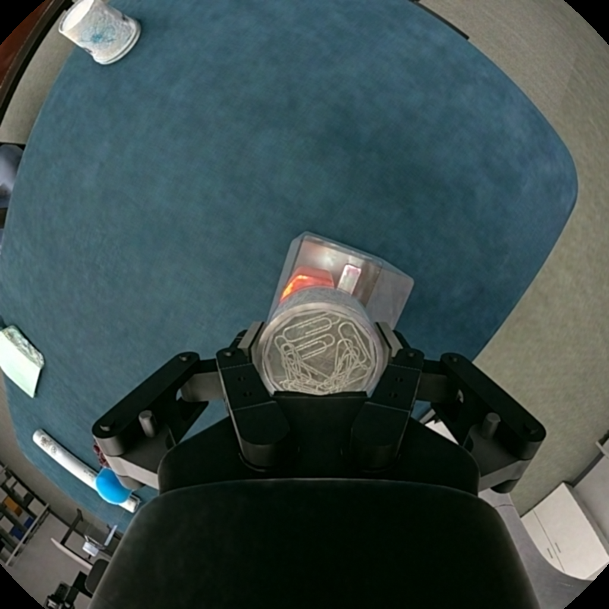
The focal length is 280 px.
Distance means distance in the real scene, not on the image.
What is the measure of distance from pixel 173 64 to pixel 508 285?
17.72 inches

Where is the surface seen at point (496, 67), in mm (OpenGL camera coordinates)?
(220, 271, -174)

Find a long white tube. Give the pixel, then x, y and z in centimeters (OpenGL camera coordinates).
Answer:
(87, 477), at (-48.1, -38.3, -38.7)

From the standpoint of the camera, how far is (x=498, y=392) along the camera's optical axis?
7.5cm

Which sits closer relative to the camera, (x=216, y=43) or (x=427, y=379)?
(x=427, y=379)

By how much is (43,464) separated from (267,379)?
988 millimetres

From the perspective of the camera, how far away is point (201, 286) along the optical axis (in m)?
0.272

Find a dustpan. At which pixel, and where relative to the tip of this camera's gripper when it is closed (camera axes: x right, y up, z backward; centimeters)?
[30,361], offset (-49.9, -8.3, -15.8)

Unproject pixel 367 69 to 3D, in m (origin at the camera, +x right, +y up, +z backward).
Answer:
(0.061, 0.229, -0.196)

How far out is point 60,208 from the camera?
248mm

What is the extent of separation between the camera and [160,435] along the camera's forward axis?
7.1cm

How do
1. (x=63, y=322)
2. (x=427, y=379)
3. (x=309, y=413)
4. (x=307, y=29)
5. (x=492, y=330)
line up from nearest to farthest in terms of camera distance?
(x=309, y=413), (x=427, y=379), (x=307, y=29), (x=492, y=330), (x=63, y=322)

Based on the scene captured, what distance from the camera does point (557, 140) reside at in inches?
7.56

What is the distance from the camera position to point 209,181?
0.239 m

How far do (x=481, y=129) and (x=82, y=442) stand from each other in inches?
32.12

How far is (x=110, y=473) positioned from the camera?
237mm

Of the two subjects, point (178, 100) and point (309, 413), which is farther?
point (178, 100)

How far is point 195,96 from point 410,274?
0.939 ft

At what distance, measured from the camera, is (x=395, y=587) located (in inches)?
0.53
